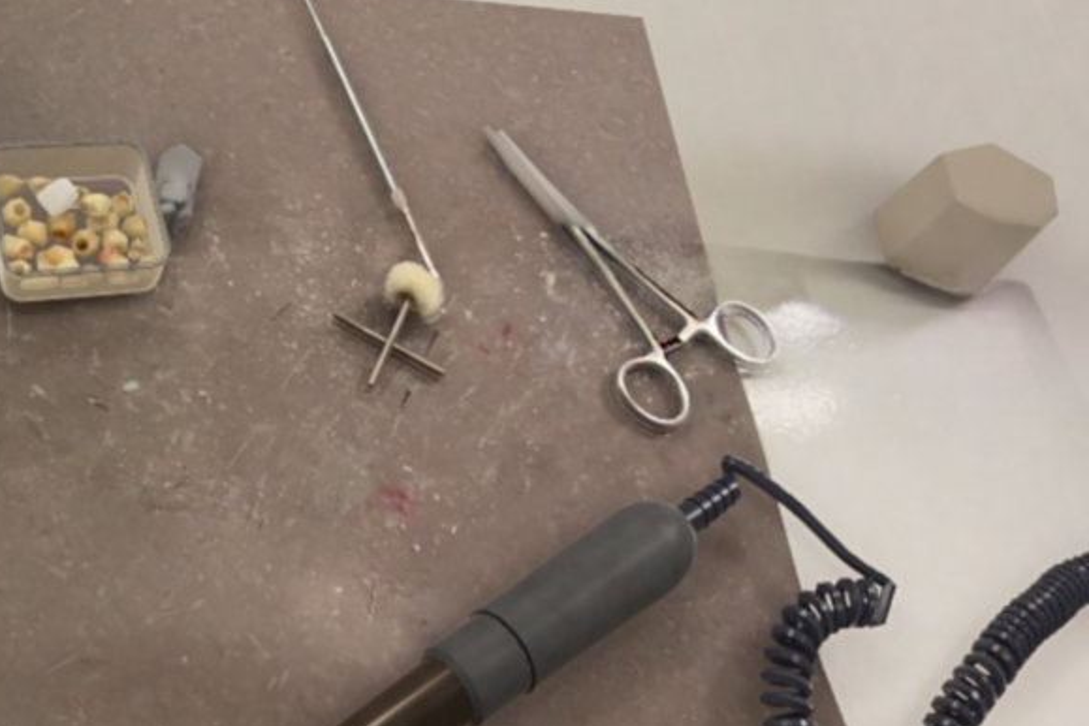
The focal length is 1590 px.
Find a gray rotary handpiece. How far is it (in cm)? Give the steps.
Pixel: (580, 585)
Edges: (440, 639), (494, 715)
Apparent size = sqrt((494 - 440)**2 + (715 - 639)**2) = 93 px
True size ~ 2.5 cm
Depth = focal length * true size / apparent size = 1590 * 2.5 / 93 = 42.7 cm
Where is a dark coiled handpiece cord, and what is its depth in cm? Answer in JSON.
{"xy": [999, 647], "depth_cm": 48.7}
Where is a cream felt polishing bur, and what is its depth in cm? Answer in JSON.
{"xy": [424, 290], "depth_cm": 50.1}
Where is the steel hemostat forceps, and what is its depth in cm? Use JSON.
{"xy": [535, 181], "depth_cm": 55.5}
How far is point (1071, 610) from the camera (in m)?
0.51
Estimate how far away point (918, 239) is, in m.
0.57
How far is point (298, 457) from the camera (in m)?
0.48
